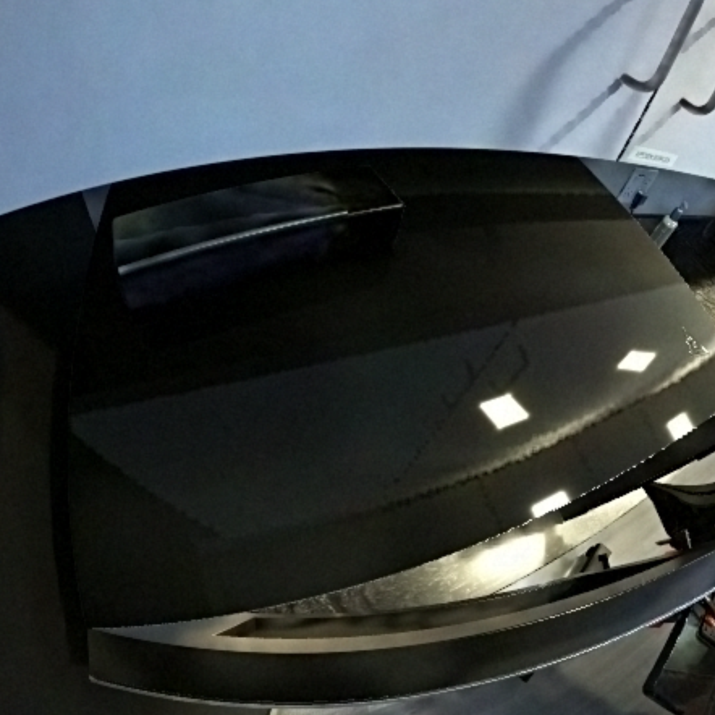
**Question:** How far back from the spot at pixel x=327, y=55 is the spot at pixel x=630, y=610 along the optical axis (inches)? Answer in a sentence.
**Answer:** The depth of the spot at pixel x=630, y=610 exceeds that of the spot at pixel x=327, y=55 by 1.2 in.

**Question:** How far back from the spot at pixel x=432, y=408 is the spot at pixel x=456, y=301 along the optical axis (inches)? Answer in a sentence.
**Answer:** The depth of the spot at pixel x=456, y=301 exceeds that of the spot at pixel x=432, y=408 by 1.9 in.

**Question:** How far back from the spot at pixel x=25, y=112 is the spot at pixel x=536, y=319 along the optical axis (inches)? Answer in a sentence.
**Answer:** The depth of the spot at pixel x=536, y=319 exceeds that of the spot at pixel x=25, y=112 by 7.1 in.

**Question:** Is the spot at pixel x=107, y=102 at less than 4 in from the camera? (Y/N)
**Answer:** N.

**Question:** Distance, the spot at pixel x=432, y=408 to the spot at pixel x=536, y=319 (inches)? Answer in a sentence.
**Answer:** The vector from the spot at pixel x=432, y=408 to the spot at pixel x=536, y=319 has a length of 4.8 in.

**Question:** Between the spot at pixel x=327, y=55 and the spot at pixel x=25, y=112, how far is it (inches)? Answer in a sentence.
**Answer:** The segment joining the spot at pixel x=25, y=112 and the spot at pixel x=327, y=55 has a length of 5.6 in.

